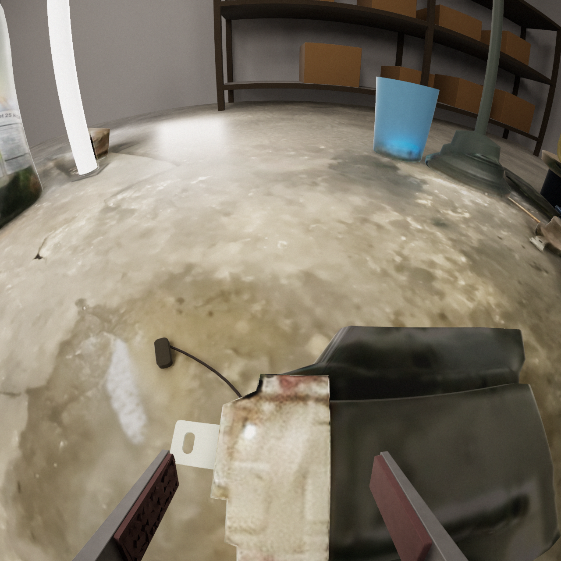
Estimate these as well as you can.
Q1. Let me know the depth of the white pipe at (x=71, y=122).
A) 136 cm
B) 67 cm
A1. B)

Q2. Let me know the depth of the blue bucket at (x=412, y=118).
A) 74 cm
B) 31 cm
C) 48 cm
D) 115 cm
A2. A)

Q3. Let me know the depth of the point at (x=69, y=45).
A) 49 cm
B) 103 cm
A3. A)

Q4. Let me know the depth of the point at (x=303, y=474).
A) 21 cm
B) 6 cm
C) 11 cm
A4. C)

Q5. Let me know the depth of the point at (x=303, y=521).
A) 7 cm
B) 10 cm
A5. B)

